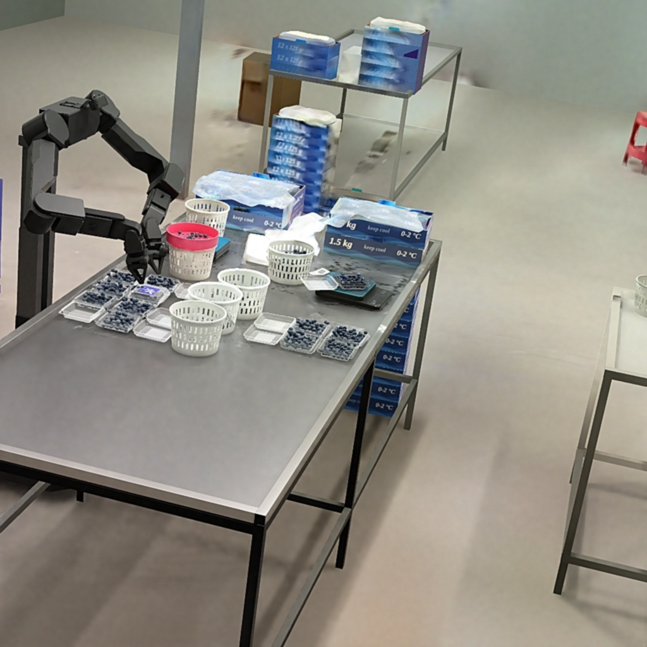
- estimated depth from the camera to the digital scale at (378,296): 4.38m
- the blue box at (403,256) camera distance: 4.78m
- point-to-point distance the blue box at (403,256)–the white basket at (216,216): 0.75m
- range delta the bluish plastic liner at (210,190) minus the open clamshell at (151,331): 0.99m
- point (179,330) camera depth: 3.72m
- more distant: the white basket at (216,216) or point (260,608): The white basket at (216,216)
